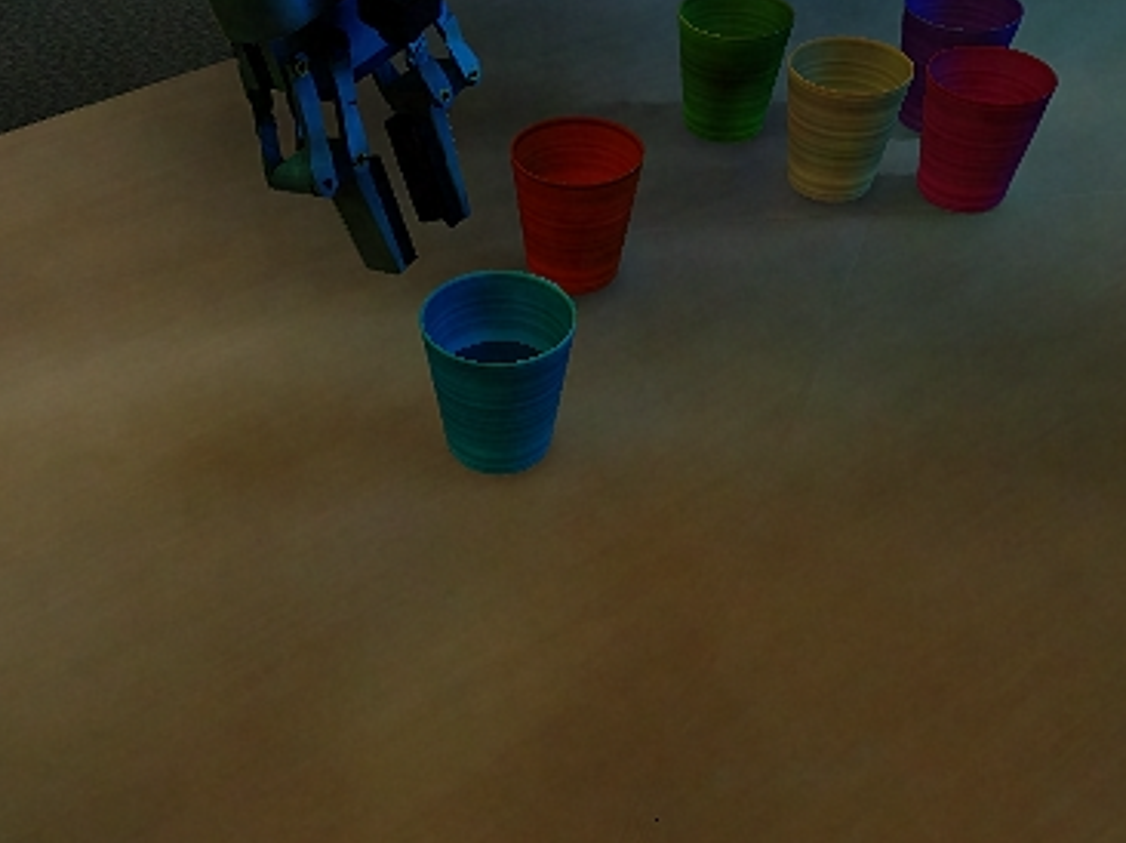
The depth at the yellow plastic cup at <826, 130> is 82.2 cm.
As the crow flies, the yellow plastic cup at <826, 130> to the orange-red plastic cup at <579, 173> is 15.9 cm.
The span of the teal-blue plastic cup at <472, 321> from edge to edge is 6.6 cm.
By my estimate, the orange-red plastic cup at <579, 173> is 80.4 cm from the camera.
Along the camera's viewing axis, the teal-blue plastic cup at <472, 321> is 68.6 cm out.
The green plastic cup at <730, 56> appears at a camera distance of 86.4 cm.
